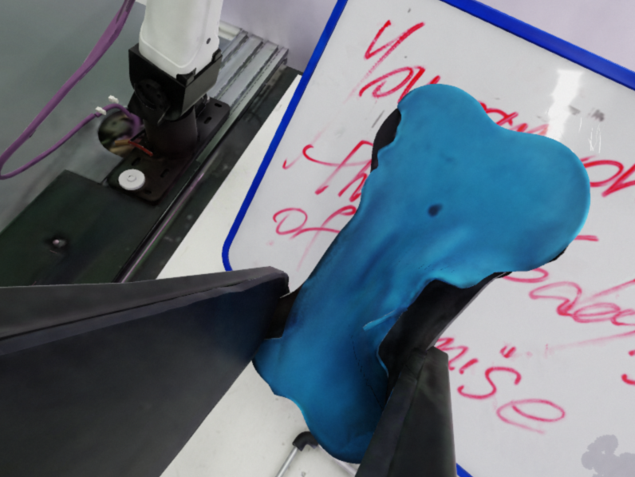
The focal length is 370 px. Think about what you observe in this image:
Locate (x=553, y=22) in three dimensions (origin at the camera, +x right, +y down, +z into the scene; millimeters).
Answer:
(314, -287, 510)

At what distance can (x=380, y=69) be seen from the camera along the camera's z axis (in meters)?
0.20

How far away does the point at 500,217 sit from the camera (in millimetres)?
64

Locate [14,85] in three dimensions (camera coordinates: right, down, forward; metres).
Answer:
(-0.414, -0.209, 0.508)

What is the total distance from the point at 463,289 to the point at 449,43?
0.16 meters

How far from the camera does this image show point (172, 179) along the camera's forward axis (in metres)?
0.47

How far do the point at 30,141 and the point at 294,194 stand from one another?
0.43m

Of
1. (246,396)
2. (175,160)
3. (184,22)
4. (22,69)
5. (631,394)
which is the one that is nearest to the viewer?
(631,394)

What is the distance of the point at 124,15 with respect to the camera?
11.97 inches

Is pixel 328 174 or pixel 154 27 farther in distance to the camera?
pixel 154 27

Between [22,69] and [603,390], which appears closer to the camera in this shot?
[603,390]

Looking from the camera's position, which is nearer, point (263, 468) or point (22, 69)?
point (263, 468)

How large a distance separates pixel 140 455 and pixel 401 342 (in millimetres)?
51

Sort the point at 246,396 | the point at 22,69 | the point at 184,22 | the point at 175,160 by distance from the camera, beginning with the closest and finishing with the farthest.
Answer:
1. the point at 184,22
2. the point at 246,396
3. the point at 175,160
4. the point at 22,69

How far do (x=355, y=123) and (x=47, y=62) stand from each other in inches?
22.02

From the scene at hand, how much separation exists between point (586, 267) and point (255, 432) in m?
0.31

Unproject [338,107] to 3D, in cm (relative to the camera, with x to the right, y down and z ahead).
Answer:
(1.2, -7.5, 21.8)

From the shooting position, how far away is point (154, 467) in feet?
0.22

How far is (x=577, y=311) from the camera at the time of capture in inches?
7.17

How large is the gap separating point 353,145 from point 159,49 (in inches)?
9.61

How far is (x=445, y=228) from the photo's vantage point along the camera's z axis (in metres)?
0.07

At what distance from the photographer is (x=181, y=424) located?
0.232ft

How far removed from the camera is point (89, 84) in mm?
535
